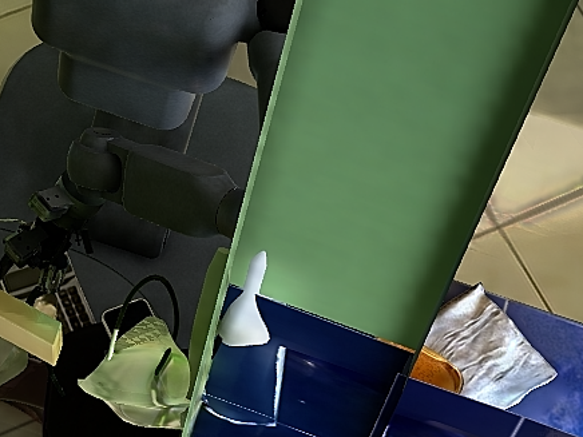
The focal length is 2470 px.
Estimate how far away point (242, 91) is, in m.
4.568
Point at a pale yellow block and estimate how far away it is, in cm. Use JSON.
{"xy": [0, 309], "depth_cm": 314.8}
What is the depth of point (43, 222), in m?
3.701
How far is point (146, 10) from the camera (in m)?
3.503
